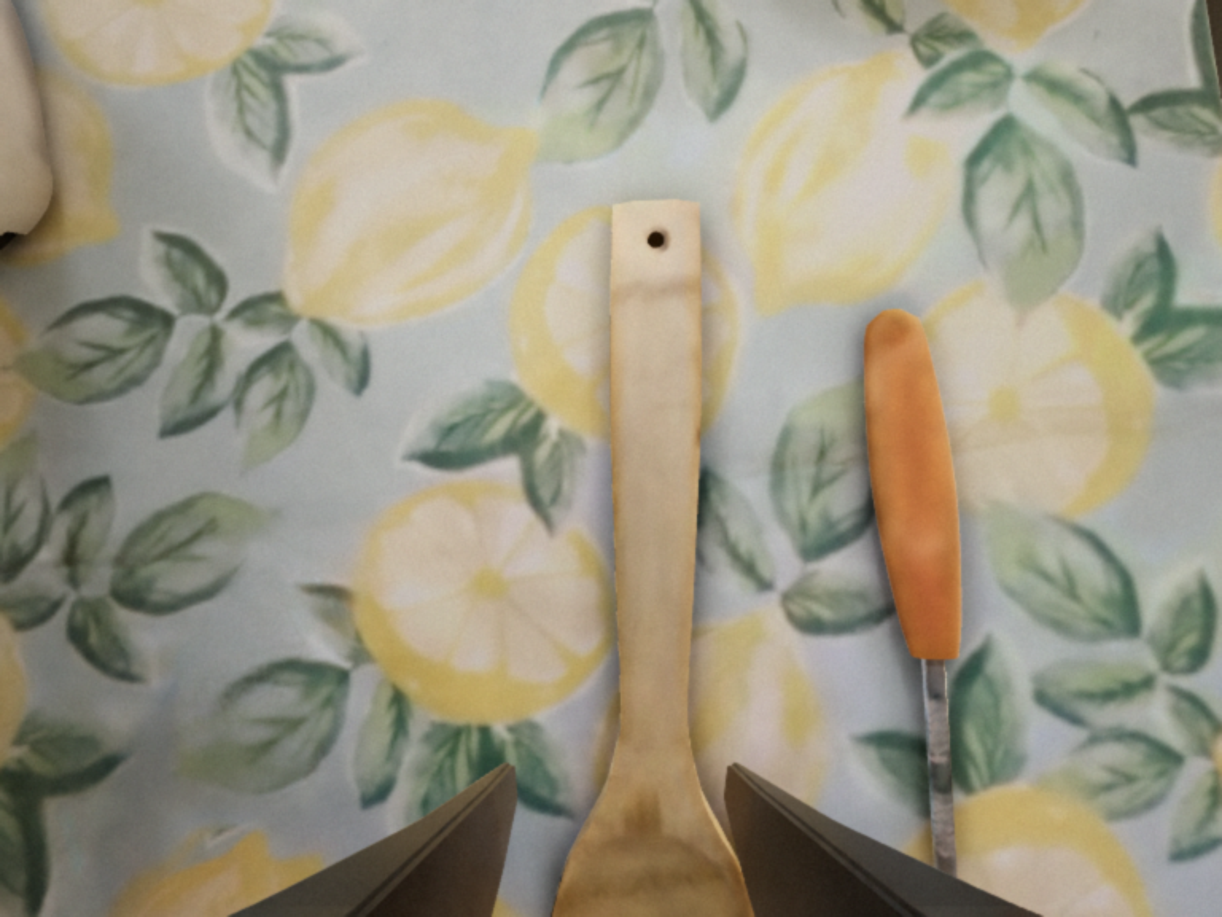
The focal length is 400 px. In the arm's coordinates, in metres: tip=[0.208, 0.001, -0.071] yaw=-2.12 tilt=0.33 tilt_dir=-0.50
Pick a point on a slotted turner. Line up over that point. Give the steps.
Slotted turner: at (890, 387)
Going straight down, the gripper lands at: (620, 731)
Gap right in the image ≈ 0.079 m
Gap up in the image ≈ 0.097 m
Image right, in the arm's axes = (cos(yaw), sin(yaw)) = (cos(-2.12), sin(-2.12)) = (-0.522, -0.853)
Image up, in the arm's axes = (-sin(yaw), cos(yaw)) = (0.853, -0.522)
Move = gap right * image right + gap up * image up = 0.079 * (-0.522, -0.853) + 0.097 * (0.853, -0.522) = (0.042, -0.118) m
New position = tip + move = (0.208, 0.001) + (0.042, -0.118) = (0.250, -0.117) m
Distance to move = sqrt(0.042^2 + (-0.118)^2) = 0.125 m
Lined up already (within 0.02 m)? 0.125 >= 0.02, so no
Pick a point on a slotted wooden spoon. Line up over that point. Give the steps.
Slotted wooden spoon: at (654, 331)
Going straight down, the gripper lands at: (620, 731)
Gap right in the image ≈ 0.011 m
Gap up in the image ≈ 0.114 m
Image right, in the arm's axes = (cos(yaw), sin(yaw)) = (cos(-2.12), sin(-2.12)) = (-0.522, -0.853)
Image up, in the arm's axes = (-sin(yaw), cos(yaw)) = (0.853, -0.522)
Move = gap right * image right + gap up * image up = 0.011 * (-0.522, -0.853) + 0.114 * (0.853, -0.522) = (0.091, -0.069) m
New position = tip + move = (0.208, 0.001) + (0.091, -0.069) = (0.299, -0.068) m
Distance to move = sqrt(0.091^2 + (-0.069)^2) = 0.114 m
Lined up already (within 0.02 m)? 0.114 >= 0.02, so no
